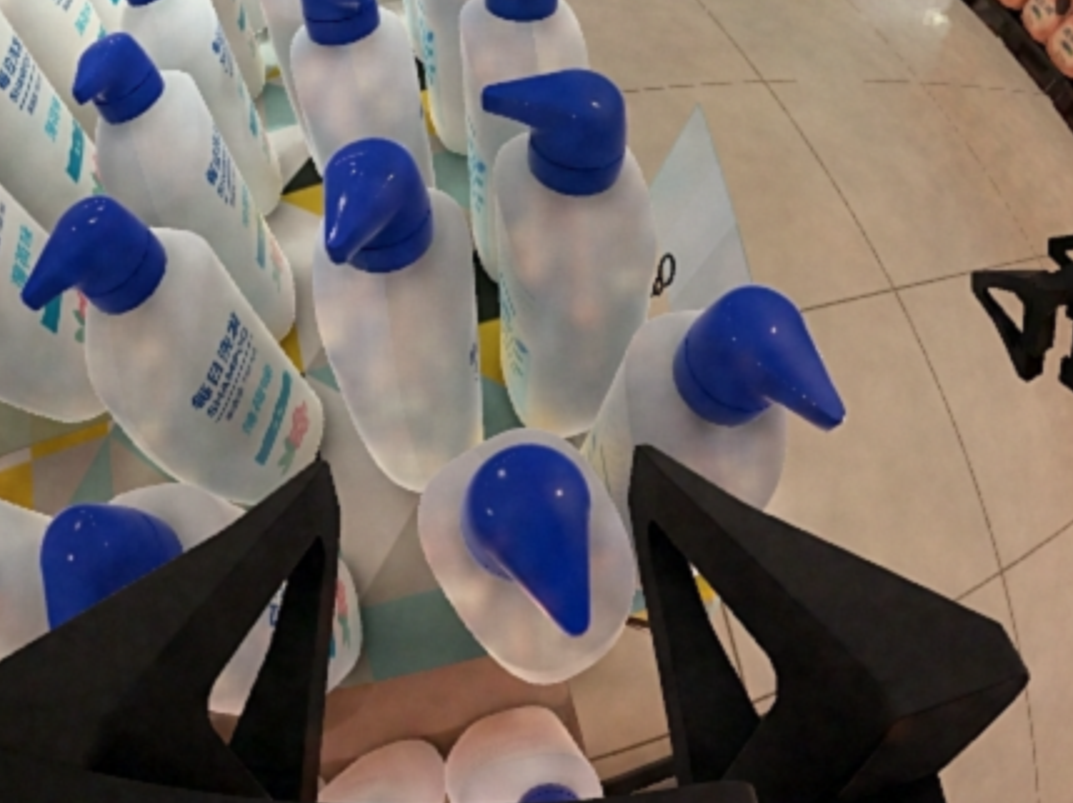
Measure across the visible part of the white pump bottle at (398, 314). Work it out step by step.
Physical span ≈ 6.0 cm
Edges: (317, 320), (477, 309)
Apparent span = √((477 − 317)² + (320 − 309)²) = 160 px
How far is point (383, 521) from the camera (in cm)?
38.5
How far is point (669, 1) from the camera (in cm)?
131.5
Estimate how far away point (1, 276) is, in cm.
21.7
